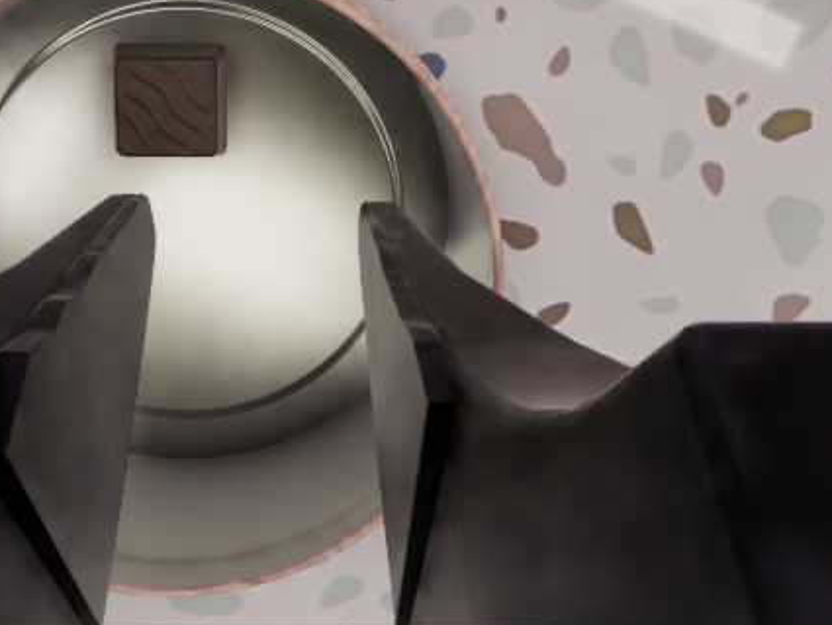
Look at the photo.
The distance from the camera to the dark chocolate at (x=192, y=100) comes out to 23.3 cm.
Measured across, the dark chocolate at (x=192, y=100) comes to 2.7 cm.
